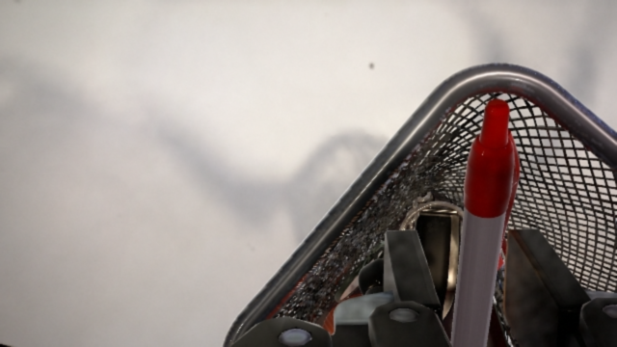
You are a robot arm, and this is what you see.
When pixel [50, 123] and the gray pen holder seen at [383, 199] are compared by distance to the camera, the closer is the gray pen holder seen at [383, 199].
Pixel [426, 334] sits 12 cm from the camera.
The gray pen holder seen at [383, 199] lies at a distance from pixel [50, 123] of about 15 cm.
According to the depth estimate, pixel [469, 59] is 27 cm from the camera.
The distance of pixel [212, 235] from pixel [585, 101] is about 14 cm.
